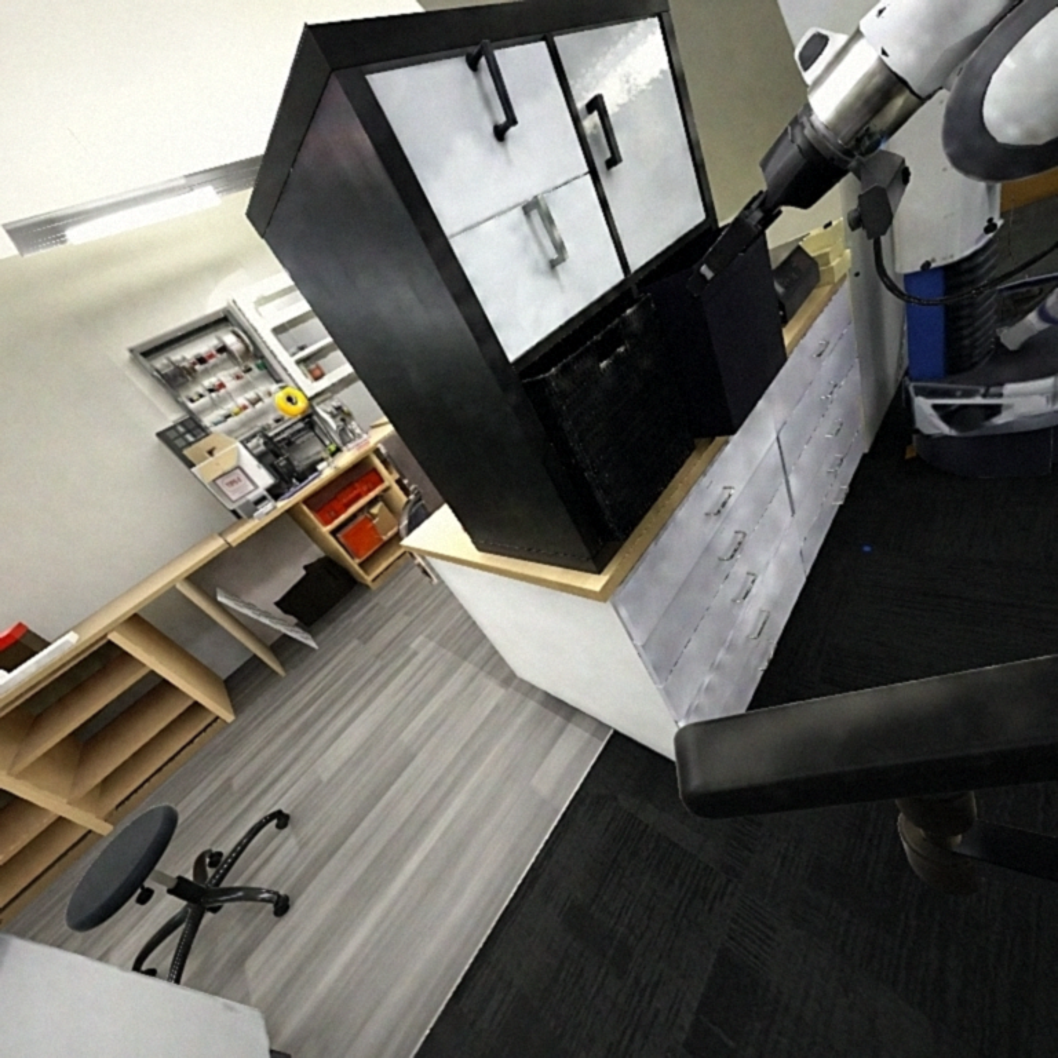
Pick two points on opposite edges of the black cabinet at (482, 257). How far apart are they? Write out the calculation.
Physical size: about 65.7 cm
Endpoints: (246, 208), (637, 289)
Size in the image = sqrt((637 - 246)^2 + (289 - 208)^2) = 399 px
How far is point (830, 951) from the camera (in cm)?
86.5
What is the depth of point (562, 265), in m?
0.667
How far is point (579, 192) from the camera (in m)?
0.679
